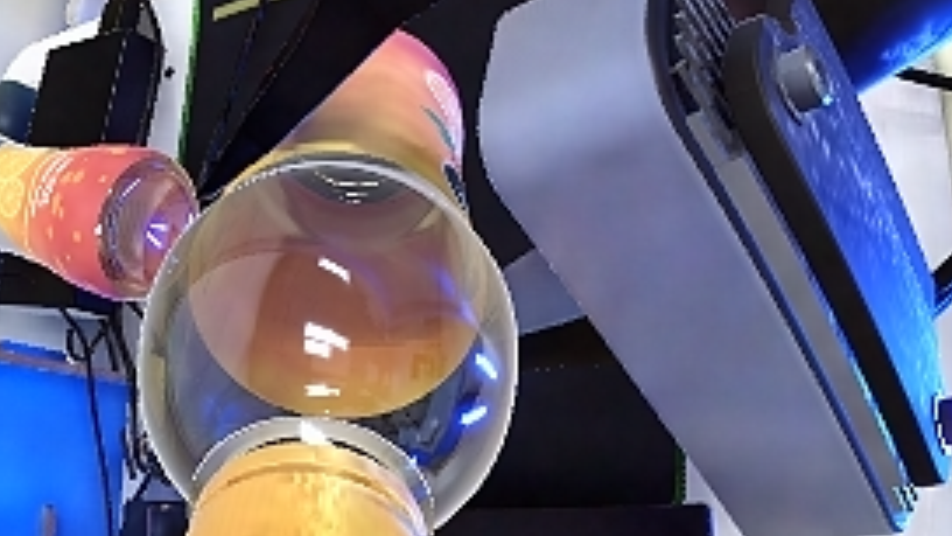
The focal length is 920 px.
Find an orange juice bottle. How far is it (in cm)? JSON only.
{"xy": [414, 338], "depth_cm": 12.5}
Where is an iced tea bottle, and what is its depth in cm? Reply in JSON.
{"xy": [106, 250], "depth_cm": 36.8}
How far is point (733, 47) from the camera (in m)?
0.074
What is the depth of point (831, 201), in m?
0.076
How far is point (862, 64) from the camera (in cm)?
14.1
